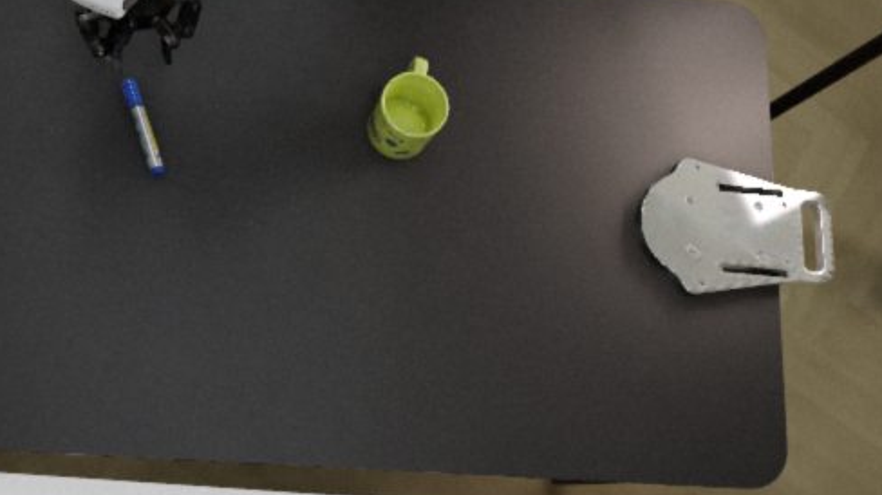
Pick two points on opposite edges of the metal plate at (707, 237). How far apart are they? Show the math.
Actual span ≈ 16.6 cm
Opposite edges: (728, 170), (739, 288)
Span in the image = √((739 − 728)² + (288 − 170)²) = 119 px
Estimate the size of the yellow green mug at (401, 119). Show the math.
Actual span ≈ 12.2 cm
Opposite edges: (374, 147), (438, 83)
Span in the image = √((438 − 374)² + (147 − 83)²) = 91 px
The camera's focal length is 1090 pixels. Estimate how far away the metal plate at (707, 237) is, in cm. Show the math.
Depth = focal length × actual span / span in the image = 1090 × 16.6 / 119 = 152.1 cm
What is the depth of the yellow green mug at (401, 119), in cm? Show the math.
Depth = focal length × actual span / span in the image = 1090 × 12.2 / 91 = 146.1 cm
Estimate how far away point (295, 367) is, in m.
1.340
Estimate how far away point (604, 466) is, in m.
1.386
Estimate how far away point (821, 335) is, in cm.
231.5
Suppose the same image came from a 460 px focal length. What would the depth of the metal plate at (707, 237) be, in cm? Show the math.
Depth = focal length × actual span / span in the image = 460 × 16.6 / 119 = 64.2 cm
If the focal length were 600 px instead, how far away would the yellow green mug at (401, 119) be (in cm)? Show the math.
Depth = focal length × actual span / span in the image = 600 × 12.2 / 91 = 80.4 cm
